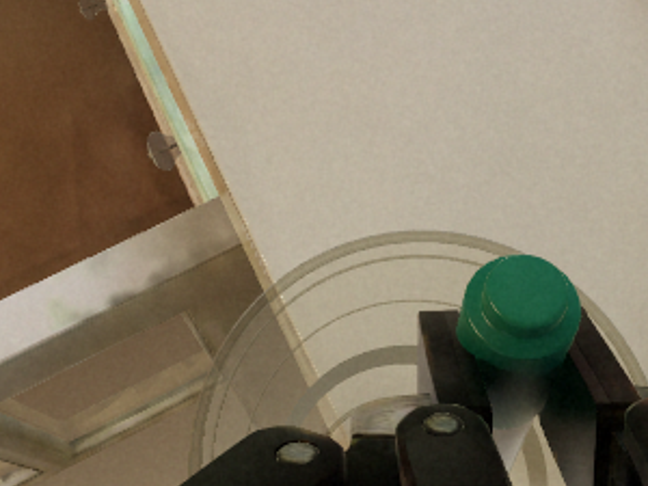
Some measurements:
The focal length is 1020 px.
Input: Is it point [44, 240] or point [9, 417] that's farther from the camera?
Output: point [44, 240]
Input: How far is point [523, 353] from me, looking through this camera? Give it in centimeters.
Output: 14.3
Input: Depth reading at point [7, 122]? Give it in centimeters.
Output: 152.4
